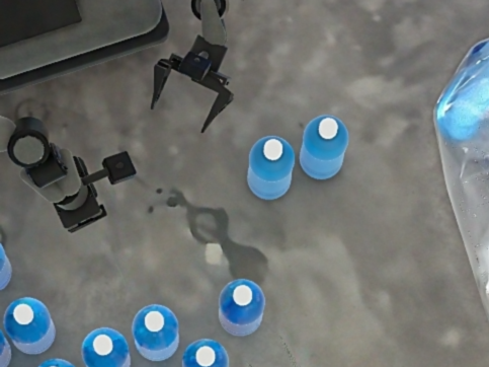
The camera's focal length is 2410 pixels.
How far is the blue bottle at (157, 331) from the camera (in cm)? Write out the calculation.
Real size: about 7.5 cm
Edge pixels: (133, 337), (177, 328)
Size in the image = sqrt((177 - 133)^2 + (337 - 328)^2) = 45 px
Depth = focal length * real size / size in the image = 2410 * 7.5 / 45 = 401.7 cm
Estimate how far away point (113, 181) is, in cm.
380.1
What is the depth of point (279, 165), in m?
4.040
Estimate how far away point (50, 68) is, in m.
4.154
